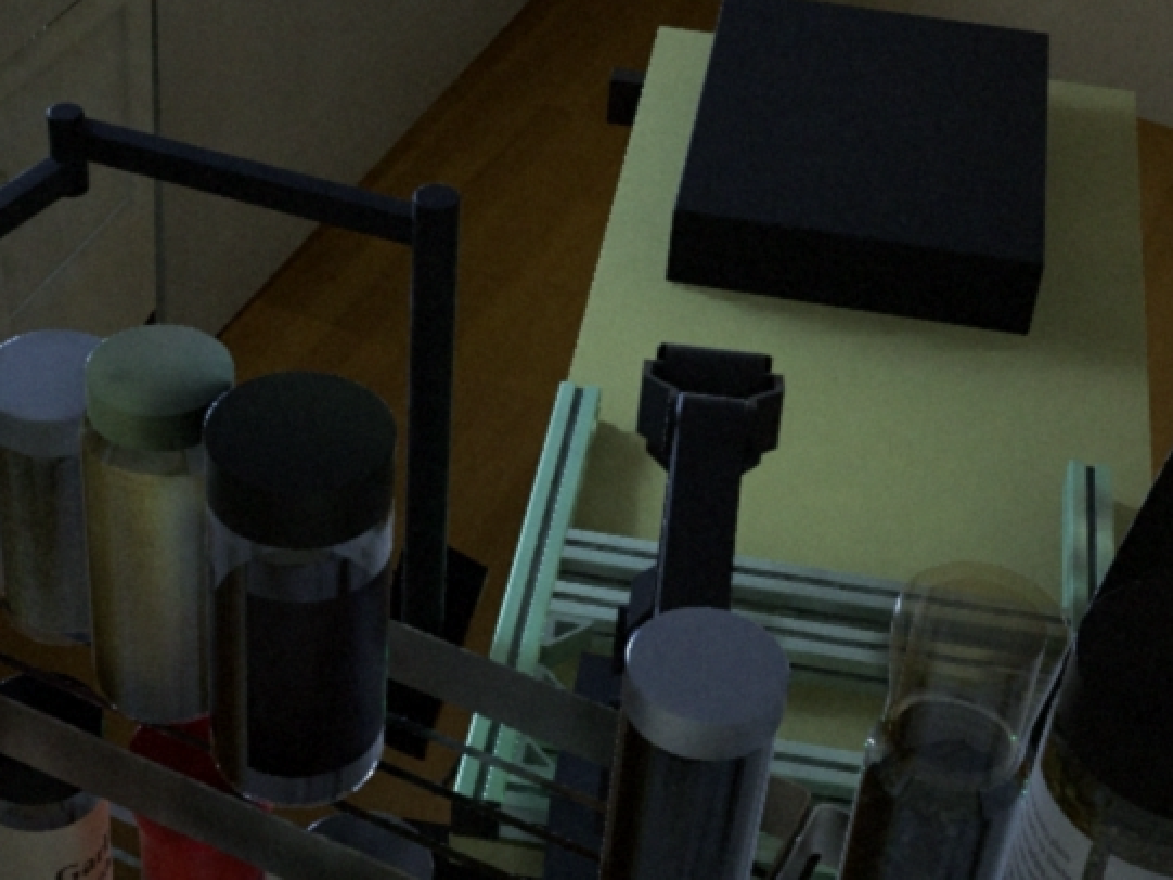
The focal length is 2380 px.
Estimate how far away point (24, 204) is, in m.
1.746
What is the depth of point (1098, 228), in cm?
248.2
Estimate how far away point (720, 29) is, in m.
2.575
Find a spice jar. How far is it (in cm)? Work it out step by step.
Location: (707, 768)
Edge pixels: (618, 739), (771, 757)
Size in the image = sqrt((771 - 618)^2 + (757 - 739)^2) = 154 px
Real size: about 4.1 cm
Depth = focal length * real size / size in the image = 2380 * 4.1 / 154 = 63.4 cm
